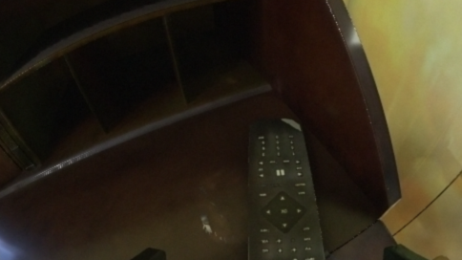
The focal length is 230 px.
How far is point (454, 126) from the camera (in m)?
0.458
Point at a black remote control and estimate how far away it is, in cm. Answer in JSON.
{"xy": [270, 243], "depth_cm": 15.7}
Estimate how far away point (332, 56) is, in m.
0.187
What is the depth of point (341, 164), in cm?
23.5
